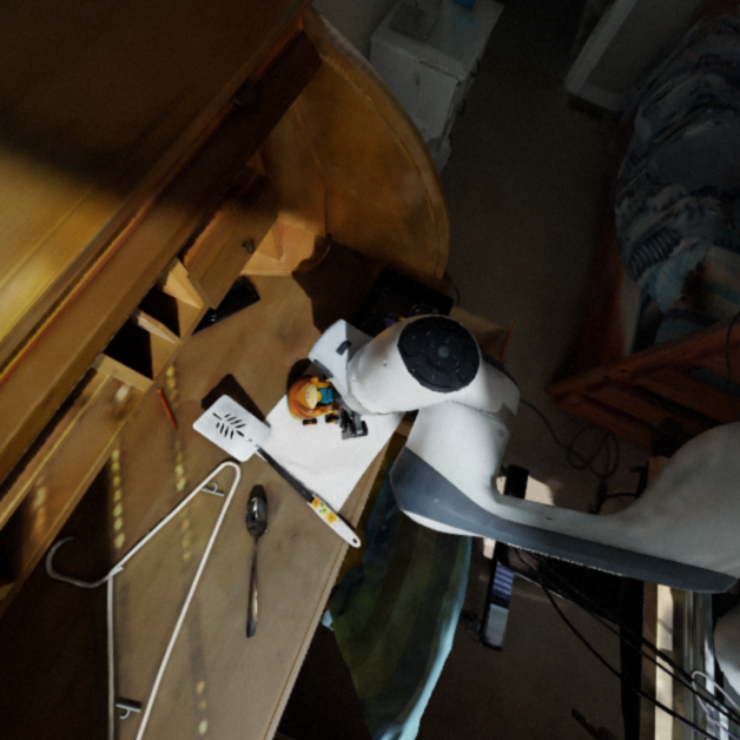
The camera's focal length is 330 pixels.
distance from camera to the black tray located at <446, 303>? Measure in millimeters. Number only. 721
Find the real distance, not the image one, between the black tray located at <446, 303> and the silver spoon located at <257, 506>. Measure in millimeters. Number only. 546
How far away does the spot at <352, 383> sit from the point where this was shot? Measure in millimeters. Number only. 369
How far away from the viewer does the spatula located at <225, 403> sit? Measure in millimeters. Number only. 595
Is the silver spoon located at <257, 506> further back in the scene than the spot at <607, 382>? no
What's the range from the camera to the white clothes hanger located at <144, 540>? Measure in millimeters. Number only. 555
